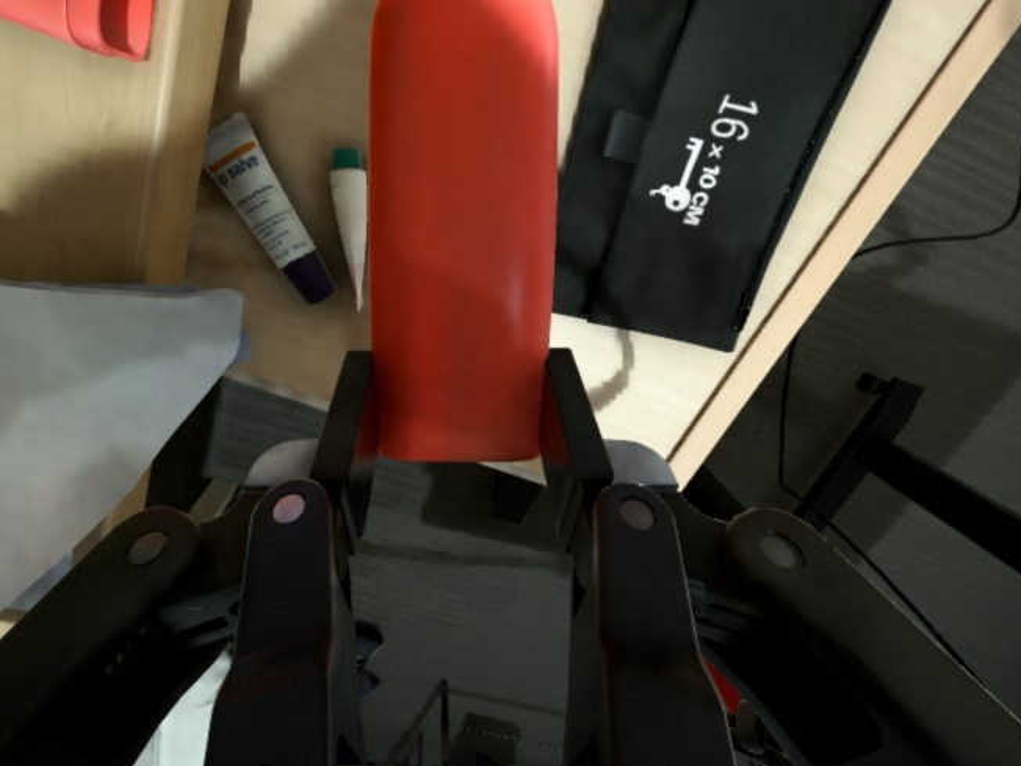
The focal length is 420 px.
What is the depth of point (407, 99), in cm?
7.9
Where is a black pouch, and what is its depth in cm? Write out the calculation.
Location: (733, 138)
Opposite edges: (589, 77), (820, 150)
Span in the image = √((820 - 589)² + (150 - 77)²) = 242 px
Real span ≈ 10.1 cm
Depth = focal length · real span / span in the image = 420 · 10.1 / 242 = 17.5 cm
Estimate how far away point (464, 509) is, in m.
1.126
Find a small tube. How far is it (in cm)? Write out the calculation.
Location: (234, 163)
Opposite edges: (217, 127), (288, 262)
Span in the image = √((288 - 217)² + (262 - 127)²) = 153 px
Real span ≈ 6.3 cm
Depth = focal length · real span / span in the image = 420 · 6.3 / 153 = 17.3 cm
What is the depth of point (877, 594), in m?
0.055
